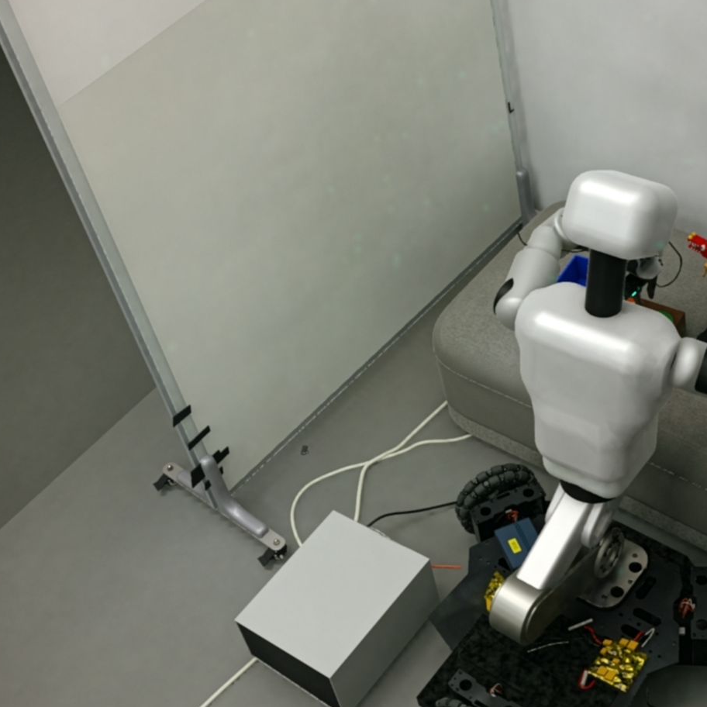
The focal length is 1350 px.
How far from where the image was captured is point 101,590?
3.129 meters

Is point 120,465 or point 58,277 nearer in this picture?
point 120,465

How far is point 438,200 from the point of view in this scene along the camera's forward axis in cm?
329.5

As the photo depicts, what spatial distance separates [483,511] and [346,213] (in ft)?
2.428

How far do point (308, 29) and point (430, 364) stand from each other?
100.7 centimetres

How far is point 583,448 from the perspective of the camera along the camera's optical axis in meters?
2.397

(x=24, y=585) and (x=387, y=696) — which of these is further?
(x=24, y=585)

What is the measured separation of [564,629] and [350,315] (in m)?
0.944

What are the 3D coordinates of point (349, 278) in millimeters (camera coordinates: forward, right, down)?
(3160, -10, -176)

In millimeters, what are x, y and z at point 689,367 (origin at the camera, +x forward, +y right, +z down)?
(2230, 557, 24)

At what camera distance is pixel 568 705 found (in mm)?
2558

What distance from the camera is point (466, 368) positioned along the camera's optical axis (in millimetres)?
3004

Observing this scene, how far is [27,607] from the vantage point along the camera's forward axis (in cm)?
313.6

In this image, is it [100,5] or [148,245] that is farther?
[148,245]

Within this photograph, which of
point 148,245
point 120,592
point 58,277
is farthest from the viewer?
point 58,277

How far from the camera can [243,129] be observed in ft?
8.912

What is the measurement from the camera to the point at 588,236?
7.196 ft

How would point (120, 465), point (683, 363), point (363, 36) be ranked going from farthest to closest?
point (120, 465) → point (363, 36) → point (683, 363)

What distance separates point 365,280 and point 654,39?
0.852 metres

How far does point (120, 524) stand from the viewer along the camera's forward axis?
3.254 meters

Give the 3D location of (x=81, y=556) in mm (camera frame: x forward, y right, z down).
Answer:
(3208, -649, 486)

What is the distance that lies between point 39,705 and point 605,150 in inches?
73.10

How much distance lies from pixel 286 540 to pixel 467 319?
66.6 cm
